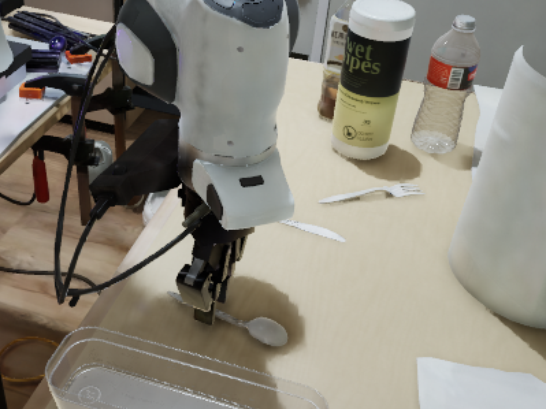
Question: Quick one: is the wipes canister seen at (367, 119) under 0.21 m wide?
A. No B. Yes
Answer: B

Question: Find which of the wipes canister seen at (367, 119) and the white plastic spoon seen at (264, 328) lies farther from the camera.
A. the white plastic spoon B. the wipes canister
Answer: B

Question: Check whether the width of the small plastic bottle seen at (442, 88) is under 0.029 m.
A. Yes B. No
Answer: B

Question: distance the wipes canister seen at (367, 119) and the white plastic fork seen at (394, 190)
A. 0.031 m B. 0.106 m C. 0.047 m D. 0.071 m
Answer: B

Question: Please report the distance between the lens and the clear plastic container seen at (169, 393).
A. 1.012 m B. 0.506 m C. 0.716 m D. 0.357 m
Answer: C

